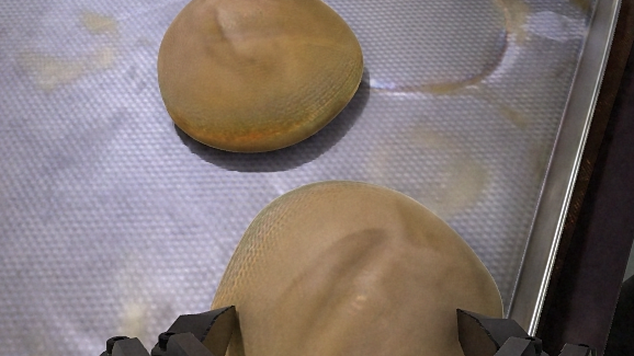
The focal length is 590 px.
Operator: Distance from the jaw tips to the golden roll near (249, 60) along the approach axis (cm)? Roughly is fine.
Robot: 6 cm more.
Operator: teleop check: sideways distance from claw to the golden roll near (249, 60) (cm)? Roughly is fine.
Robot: Should be 5 cm left.
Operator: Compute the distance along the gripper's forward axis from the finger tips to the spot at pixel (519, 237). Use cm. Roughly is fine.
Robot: 5 cm in the pointing direction.
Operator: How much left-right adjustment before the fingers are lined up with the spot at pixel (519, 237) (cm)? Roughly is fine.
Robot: For the spot at pixel (519, 237): 9 cm right.
